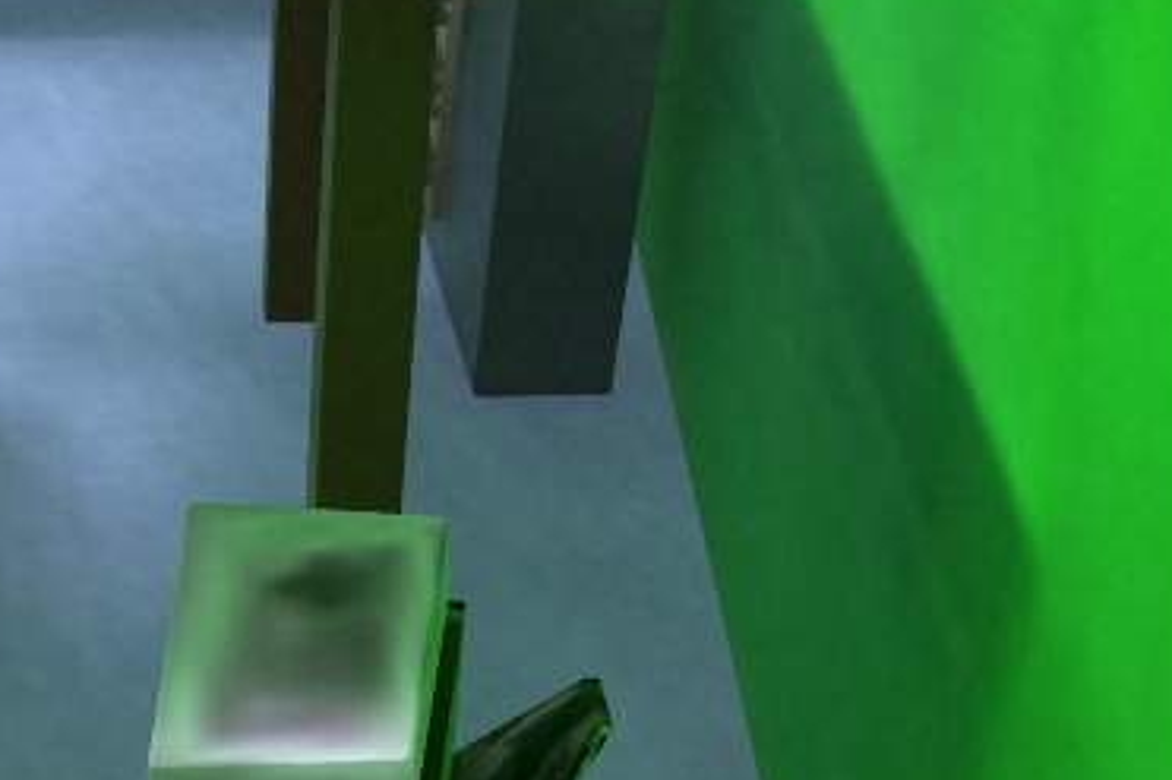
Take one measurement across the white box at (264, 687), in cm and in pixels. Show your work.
Actual span ≈ 9.6 cm
Edge pixels: (161, 680), (432, 700)
Apparent span = sqrt((432 - 161)^2 + (700 - 680)^2) = 272 px
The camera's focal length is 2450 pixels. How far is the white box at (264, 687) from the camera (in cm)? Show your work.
Depth = focal length * actual span / apparent span = 2450 * 9.6 / 272 = 86.5 cm
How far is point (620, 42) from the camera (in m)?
1.966
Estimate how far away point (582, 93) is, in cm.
198.5
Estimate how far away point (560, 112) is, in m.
1.991
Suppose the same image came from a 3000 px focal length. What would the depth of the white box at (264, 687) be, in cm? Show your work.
Depth = focal length * actual span / apparent span = 3000 * 9.6 / 272 = 105.9 cm
